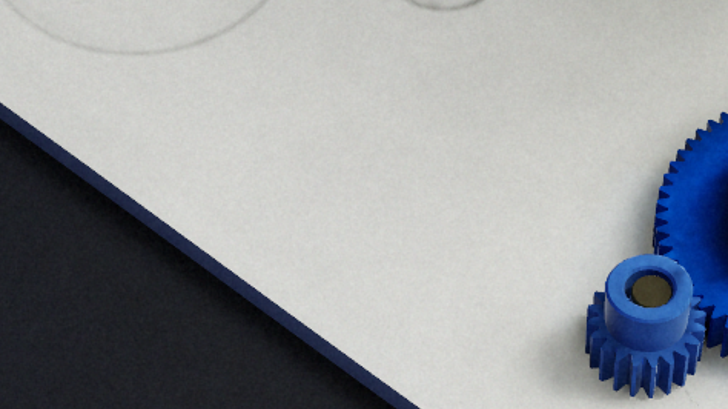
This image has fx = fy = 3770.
Say the depth of the small blue gear near (676,325). Write numbers in words.

Twenty-seven inches.

Need depth of the spot at (338,8) from the camera. Write numbers in words.

Thirty inches.

How far is the spot at (532,383) from where the picture was taken? Write numbers in words.

Twenty-seven inches.

What's the depth to the spot at (34,131)? Write numbers in words.

Twenty-nine inches.

